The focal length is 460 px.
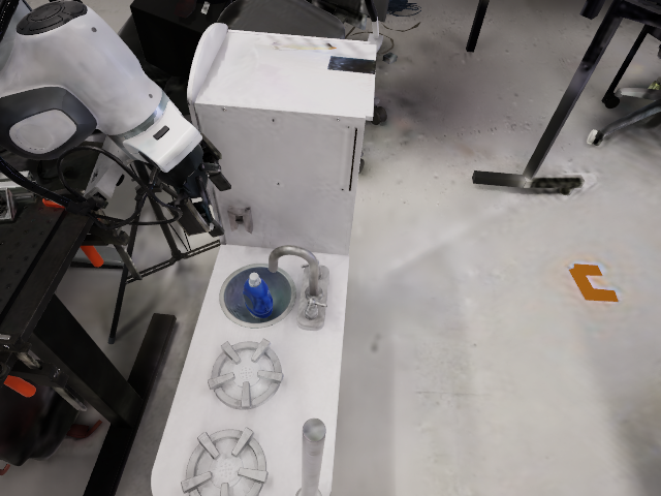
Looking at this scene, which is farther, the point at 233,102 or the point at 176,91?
the point at 176,91

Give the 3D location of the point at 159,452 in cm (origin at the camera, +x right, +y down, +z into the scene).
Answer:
(-29.3, 34.9, 78.3)

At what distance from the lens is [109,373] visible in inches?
41.46

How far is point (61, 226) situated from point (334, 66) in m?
0.56

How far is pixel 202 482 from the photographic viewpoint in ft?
2.41

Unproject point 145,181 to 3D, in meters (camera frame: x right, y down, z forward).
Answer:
(-0.498, -0.179, 1.227)

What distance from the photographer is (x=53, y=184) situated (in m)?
0.82

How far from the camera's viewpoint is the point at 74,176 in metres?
0.83

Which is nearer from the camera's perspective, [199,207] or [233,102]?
[199,207]

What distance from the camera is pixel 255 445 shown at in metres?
0.79

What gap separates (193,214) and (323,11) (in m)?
1.42

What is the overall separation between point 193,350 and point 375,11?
1.18m

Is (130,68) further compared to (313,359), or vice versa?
(313,359)

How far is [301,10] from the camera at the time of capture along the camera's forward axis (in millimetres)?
1734

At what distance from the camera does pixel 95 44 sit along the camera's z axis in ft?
1.54

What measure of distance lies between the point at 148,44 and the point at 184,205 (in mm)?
1640

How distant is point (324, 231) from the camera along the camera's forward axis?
1006 millimetres
